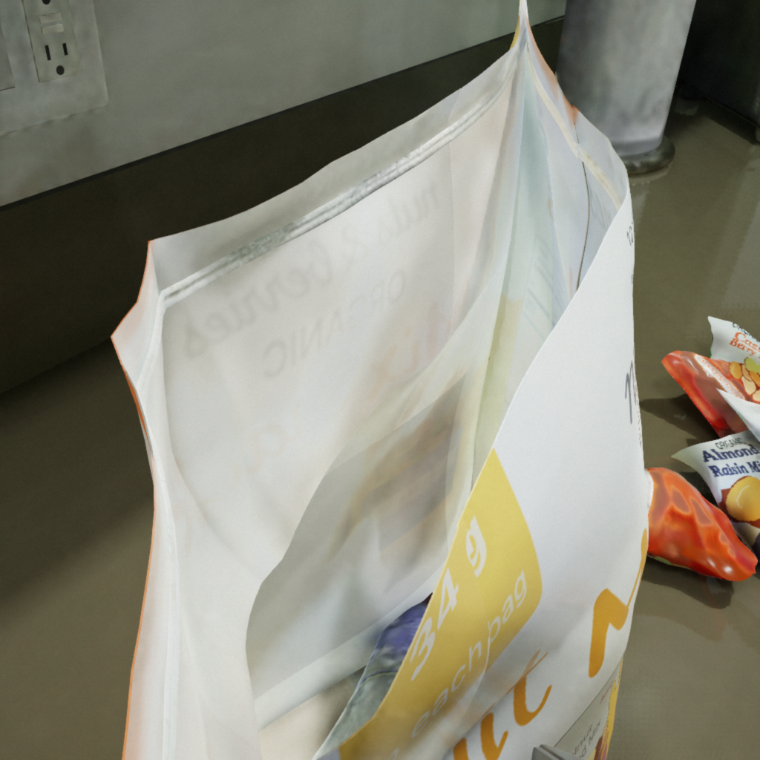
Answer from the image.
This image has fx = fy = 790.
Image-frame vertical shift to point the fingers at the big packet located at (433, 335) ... Up.
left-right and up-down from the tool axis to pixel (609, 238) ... Right by 44 millimeters, up by 96 millimeters.
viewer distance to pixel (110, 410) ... 492 millimeters.
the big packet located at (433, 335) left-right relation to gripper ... Right.
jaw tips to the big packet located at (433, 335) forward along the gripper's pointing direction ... 110 millimeters.
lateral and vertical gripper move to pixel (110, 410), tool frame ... Left by 161 millimeters, down by 90 millimeters.
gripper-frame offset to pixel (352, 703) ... Left by 6 millimeters, down by 118 millimeters, forward by 126 millimeters.
